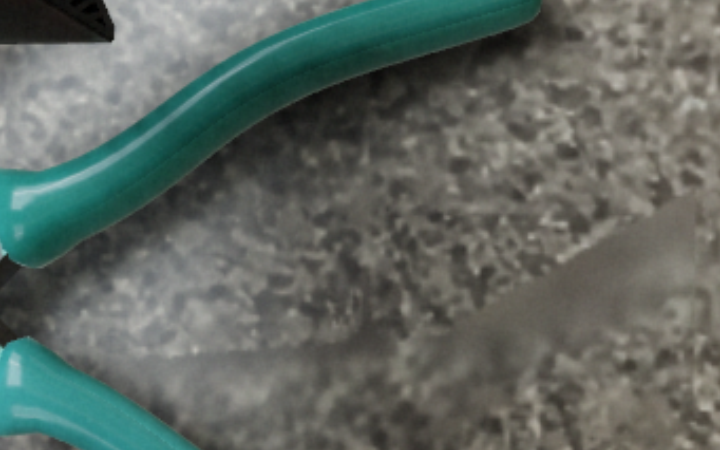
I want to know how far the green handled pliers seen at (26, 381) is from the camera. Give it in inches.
It's roughly 7.8 inches from the lens.
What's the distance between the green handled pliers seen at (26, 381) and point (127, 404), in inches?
~0.8 inches
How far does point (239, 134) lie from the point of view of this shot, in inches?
8.1 inches, roughly.
